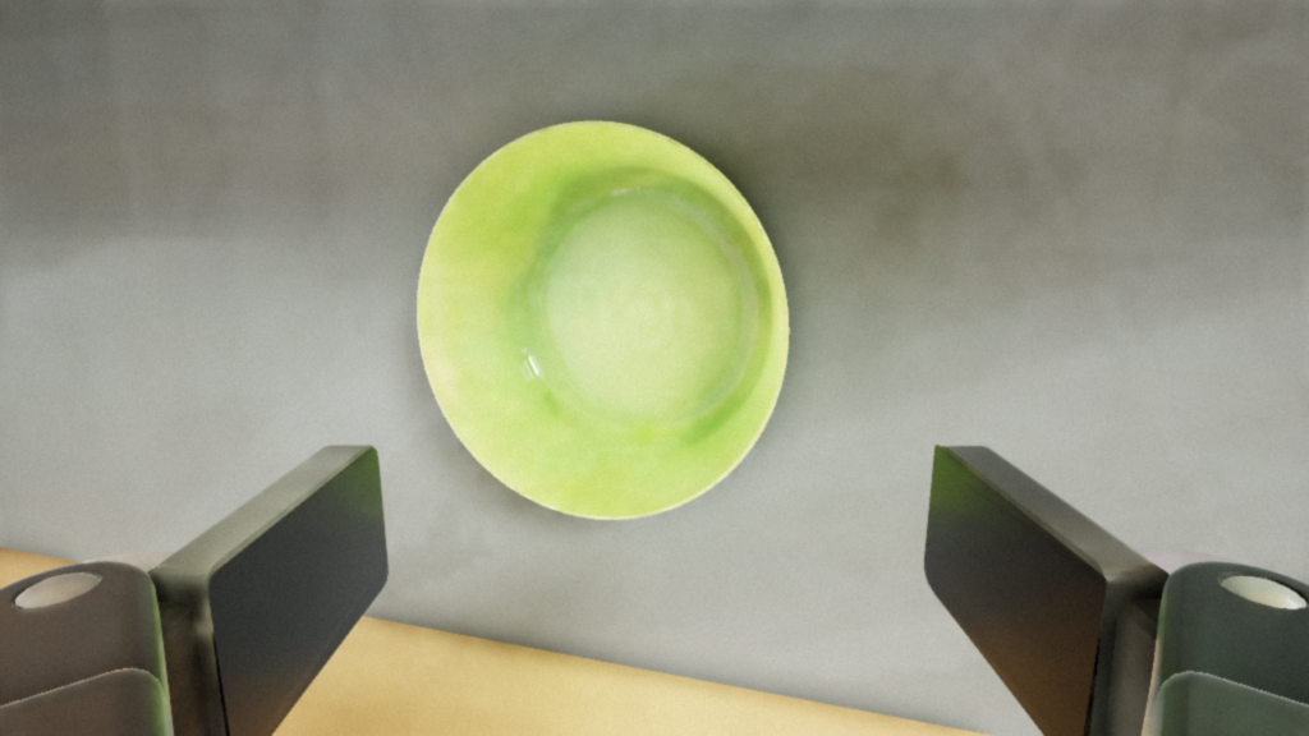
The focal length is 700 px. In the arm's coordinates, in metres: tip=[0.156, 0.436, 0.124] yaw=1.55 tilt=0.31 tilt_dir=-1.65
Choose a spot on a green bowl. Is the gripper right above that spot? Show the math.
Green bowl: pixel (665, 294)
Spot straight below the gripper: (772, 349)
Gap right in the image ≈ -0.040 m
Gap up in the image ≈ 0.015 m
Image right, in the arm's axes = (cos(yaw), sin(yaw)) = (cos(1.55), sin(1.55)) = (0.021, 1.000)
Image up, in the arm's axes = (-sin(yaw), cos(yaw)) = (-1.000, 0.021)
Move = gap right × image right + gap up × image up = -0.040 × (0.021, 1.000) + 0.015 × (-1.000, 0.021) = (-0.016, -0.040) m
New position = tip + move = (0.156, 0.436) + (-0.016, -0.040) = (0.140, 0.396) m
Length of the move = √((-0.016)² + (-0.040)²) = 0.043 m
Lined up (within 0.02 m)? 0.043 ≥ 0.02, so no
